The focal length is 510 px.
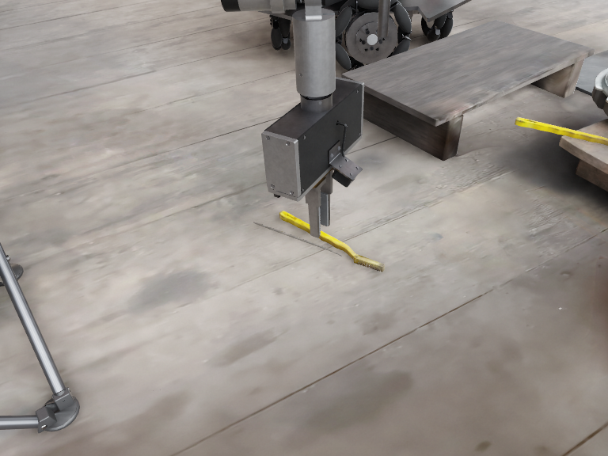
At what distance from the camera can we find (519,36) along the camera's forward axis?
1074 millimetres

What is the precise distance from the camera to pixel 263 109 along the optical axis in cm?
105.4

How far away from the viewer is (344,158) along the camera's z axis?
0.621 meters

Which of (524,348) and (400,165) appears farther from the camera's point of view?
(400,165)

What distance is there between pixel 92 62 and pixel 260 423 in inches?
42.90

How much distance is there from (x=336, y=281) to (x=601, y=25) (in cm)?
117.0

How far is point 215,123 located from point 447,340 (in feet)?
2.094

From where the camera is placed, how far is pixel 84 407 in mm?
545

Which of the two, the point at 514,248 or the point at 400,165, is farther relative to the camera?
the point at 400,165

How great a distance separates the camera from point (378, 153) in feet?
2.985

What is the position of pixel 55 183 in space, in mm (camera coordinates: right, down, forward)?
(-423, -76, 874)

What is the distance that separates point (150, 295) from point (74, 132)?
0.508 metres

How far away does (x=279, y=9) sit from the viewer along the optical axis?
499 millimetres

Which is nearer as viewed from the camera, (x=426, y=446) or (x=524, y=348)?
(x=426, y=446)

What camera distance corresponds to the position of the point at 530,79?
0.920 meters

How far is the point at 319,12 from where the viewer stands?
0.504 m

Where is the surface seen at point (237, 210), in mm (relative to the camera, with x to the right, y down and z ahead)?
(-103, -26, 796)
